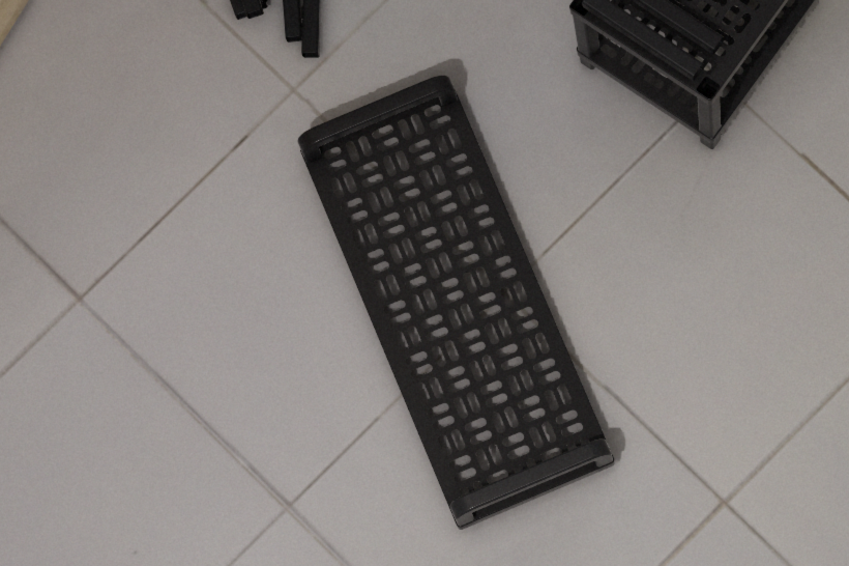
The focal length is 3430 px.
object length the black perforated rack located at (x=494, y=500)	1.8ft
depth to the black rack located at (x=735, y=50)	14.1ft
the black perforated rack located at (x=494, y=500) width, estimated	0.7ft
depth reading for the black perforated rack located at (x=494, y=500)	14.2ft
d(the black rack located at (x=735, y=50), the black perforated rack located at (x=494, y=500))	2.1ft
